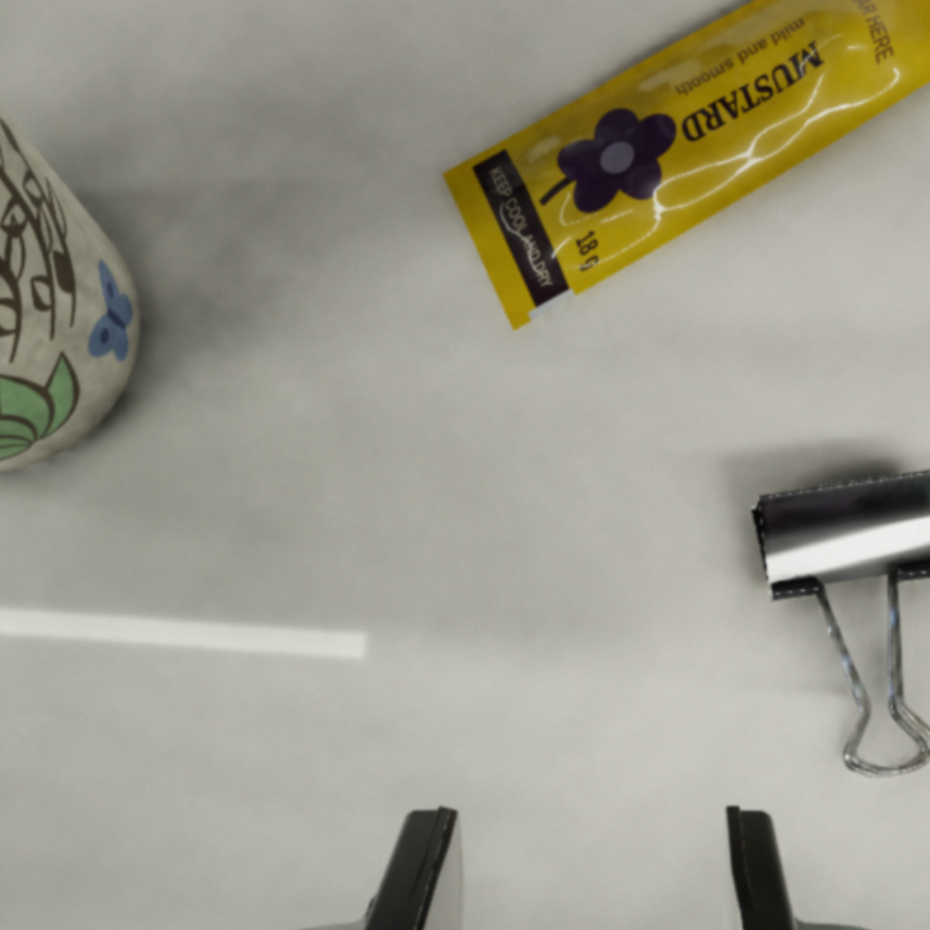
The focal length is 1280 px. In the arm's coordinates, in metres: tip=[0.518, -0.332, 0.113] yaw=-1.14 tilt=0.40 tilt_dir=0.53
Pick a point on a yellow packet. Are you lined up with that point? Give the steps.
Yellow packet: at (802, 53)
Where the gripper would land: (619, 840)
Error right in the picture ~ 0.036 m
Error up in the picture ~ 0.152 m
Picture right, in the arm's axes = (cos(yaw), sin(yaw)) = (cos(-1.14), sin(-1.14)) = (0.418, -0.909)
Picture up, in the arm's axes = (-sin(yaw), cos(yaw)) = (0.909, 0.418)
Move = error right * picture right + error up * picture up = 0.036 * (0.418, -0.909) + 0.152 * (0.909, 0.418) = (0.153, 0.031) m
Goal = tip + move = (0.518, -0.332) + (0.153, 0.031) = (0.671, -0.301) m
Length of the move = sqrt(0.153**2 + 0.031**2) = 0.156 m
Lined up (within 0.02 m)? 0.156 >= 0.02, so no
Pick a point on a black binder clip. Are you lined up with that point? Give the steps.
Black binder clip: at (835, 536)
Where the gripper would land: (619, 840)
Error right in the picture ~ 0.040 m
Error up in the picture ~ 0.056 m
Picture right, in the arm's axes = (cos(yaw), sin(yaw)) = (cos(-1.14), sin(-1.14)) = (0.418, -0.909)
Picture up, in the arm's axes = (-sin(yaw), cos(yaw)) = (0.909, 0.418)
Move = error right * picture right + error up * picture up = 0.040 * (0.418, -0.909) + 0.056 * (0.909, 0.418) = (0.068, -0.013) m
Goal = tip + move = (0.518, -0.332) + (0.068, -0.013) = (0.586, -0.345) m
Length of the move = sqrt(0.068**2 + (-0.013)**2) = 0.069 m
Lined up (within 0.02 m)? 0.069 >= 0.02, so no
